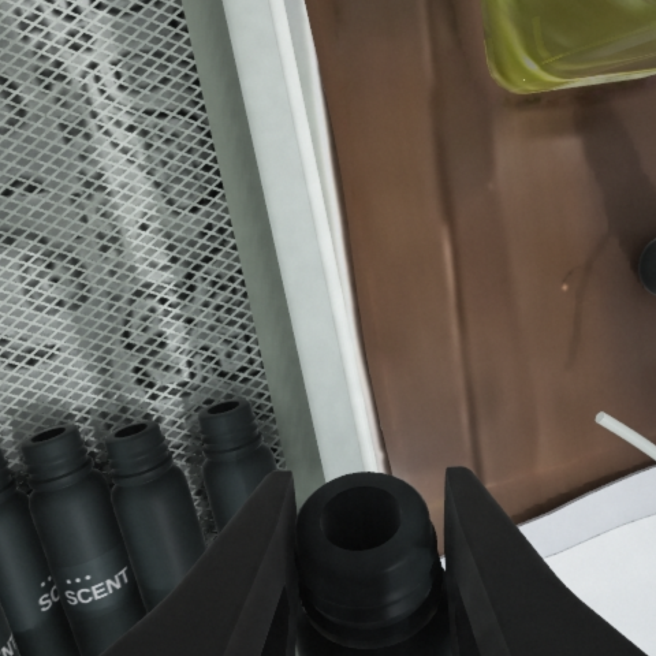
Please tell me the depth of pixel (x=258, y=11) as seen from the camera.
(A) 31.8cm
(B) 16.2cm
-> B
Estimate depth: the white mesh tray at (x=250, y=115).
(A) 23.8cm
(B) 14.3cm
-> A
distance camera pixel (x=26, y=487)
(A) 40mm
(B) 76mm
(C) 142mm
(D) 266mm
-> D
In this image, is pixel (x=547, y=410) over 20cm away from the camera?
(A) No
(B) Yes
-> B
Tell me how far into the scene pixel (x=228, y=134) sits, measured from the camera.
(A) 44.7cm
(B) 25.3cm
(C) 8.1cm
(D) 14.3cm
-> B
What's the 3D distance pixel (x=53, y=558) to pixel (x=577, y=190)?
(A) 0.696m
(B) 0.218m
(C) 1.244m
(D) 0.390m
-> B
